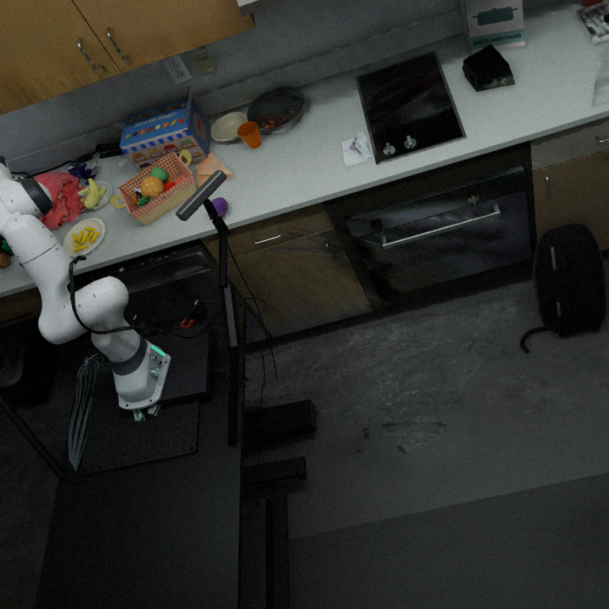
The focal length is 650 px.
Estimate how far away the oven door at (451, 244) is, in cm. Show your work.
Physical span ≈ 63.4 cm
Edge pixels: (367, 269), (528, 223)
Span in the image = sqrt((528 - 367)^2 + (269 - 223)^2) = 167 px
Depth = focal length * physical span / span in the image = 650 * 63.4 / 167 = 246.8 cm
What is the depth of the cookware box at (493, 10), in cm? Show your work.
Physical span ≈ 21.5 cm
Edge pixels: (462, 15), (522, 6)
Span in the image = sqrt((522 - 462)^2 + (15 - 6)^2) = 61 px
Depth = focal length * physical span / span in the image = 650 * 21.5 / 61 = 229.1 cm
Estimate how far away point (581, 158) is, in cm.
221.6
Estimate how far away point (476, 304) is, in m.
2.813
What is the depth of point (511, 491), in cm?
235.0
